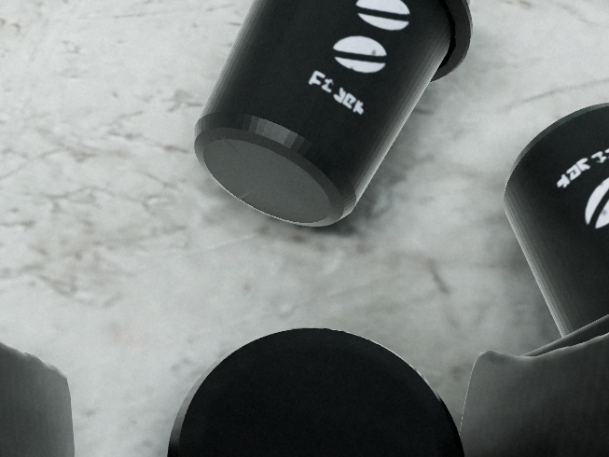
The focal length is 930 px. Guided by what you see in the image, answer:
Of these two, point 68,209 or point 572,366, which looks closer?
point 572,366

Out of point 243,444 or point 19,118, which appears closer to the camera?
point 243,444

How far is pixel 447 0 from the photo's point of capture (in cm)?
13.4

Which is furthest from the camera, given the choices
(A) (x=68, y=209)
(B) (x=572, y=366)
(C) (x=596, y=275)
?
(A) (x=68, y=209)

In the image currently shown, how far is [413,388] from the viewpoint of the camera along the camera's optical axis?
8.2 cm

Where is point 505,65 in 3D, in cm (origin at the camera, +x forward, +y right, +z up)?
(16.5, 3.5, 2.9)

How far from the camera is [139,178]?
0.146 metres

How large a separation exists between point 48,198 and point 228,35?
46 mm

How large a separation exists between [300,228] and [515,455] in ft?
0.216

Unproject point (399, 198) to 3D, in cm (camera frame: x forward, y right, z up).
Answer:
(14.7, 1.5, 0.5)

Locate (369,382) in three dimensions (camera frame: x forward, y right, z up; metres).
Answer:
(0.082, 0.006, -0.013)

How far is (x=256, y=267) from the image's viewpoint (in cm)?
13.9

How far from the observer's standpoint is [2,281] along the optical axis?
13.5 centimetres

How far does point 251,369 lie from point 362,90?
5.5 cm

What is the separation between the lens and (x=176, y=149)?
0.493 ft

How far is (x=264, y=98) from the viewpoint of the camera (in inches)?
4.82

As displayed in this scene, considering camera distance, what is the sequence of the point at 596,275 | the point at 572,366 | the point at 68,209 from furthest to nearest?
the point at 68,209, the point at 596,275, the point at 572,366

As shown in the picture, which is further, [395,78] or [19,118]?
[19,118]

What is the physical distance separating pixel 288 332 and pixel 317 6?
0.192 feet

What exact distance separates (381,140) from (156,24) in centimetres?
5.7

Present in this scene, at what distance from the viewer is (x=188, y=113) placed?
15.5 centimetres

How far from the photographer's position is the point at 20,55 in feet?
0.524
